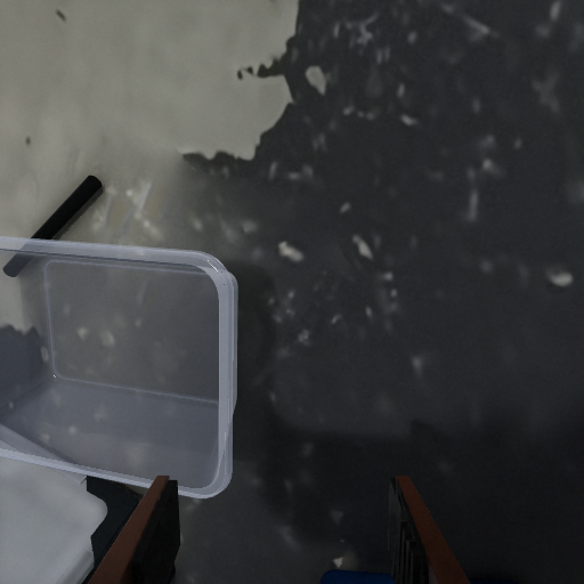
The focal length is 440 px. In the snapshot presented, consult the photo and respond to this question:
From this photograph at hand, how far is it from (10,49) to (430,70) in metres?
0.226

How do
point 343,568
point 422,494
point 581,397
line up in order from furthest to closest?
point 343,568, point 422,494, point 581,397

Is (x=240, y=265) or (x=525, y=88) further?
(x=240, y=265)

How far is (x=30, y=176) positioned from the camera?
0.842 feet

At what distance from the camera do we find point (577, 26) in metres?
0.179

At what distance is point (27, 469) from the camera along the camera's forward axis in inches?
10.98

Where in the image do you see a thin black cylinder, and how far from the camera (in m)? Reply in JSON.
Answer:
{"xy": [84, 194], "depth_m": 0.242}

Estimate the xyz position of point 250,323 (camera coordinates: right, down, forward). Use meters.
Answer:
(-0.023, 0.017, 0.243)

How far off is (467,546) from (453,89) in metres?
0.236

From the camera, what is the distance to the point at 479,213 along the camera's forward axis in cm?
20.3

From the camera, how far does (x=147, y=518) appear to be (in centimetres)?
12.9

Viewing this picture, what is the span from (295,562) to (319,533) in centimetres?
2.8

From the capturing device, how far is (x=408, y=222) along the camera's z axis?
0.694 feet

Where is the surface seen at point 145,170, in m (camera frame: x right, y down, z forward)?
(-0.080, -0.066, 0.239)

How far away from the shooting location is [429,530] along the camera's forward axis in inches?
4.87

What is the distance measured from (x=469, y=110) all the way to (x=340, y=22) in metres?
0.071

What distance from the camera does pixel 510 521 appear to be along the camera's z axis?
0.231 meters

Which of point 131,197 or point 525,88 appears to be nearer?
point 525,88
